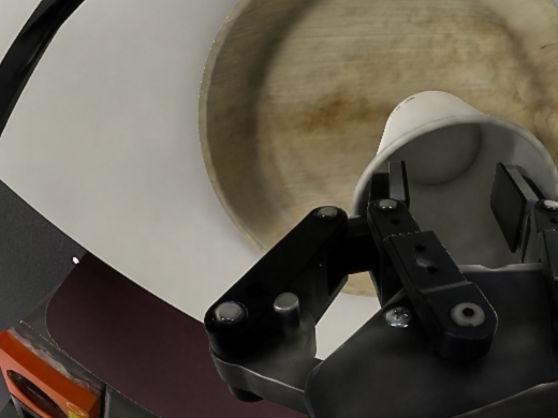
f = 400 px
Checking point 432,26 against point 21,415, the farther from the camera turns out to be point 21,415.
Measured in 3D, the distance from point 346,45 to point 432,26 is 2.2 inches.
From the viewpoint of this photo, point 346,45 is 8.9 inches away.
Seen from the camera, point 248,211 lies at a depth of 10.8 inches.
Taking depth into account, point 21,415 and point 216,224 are 52.3 inches apart.
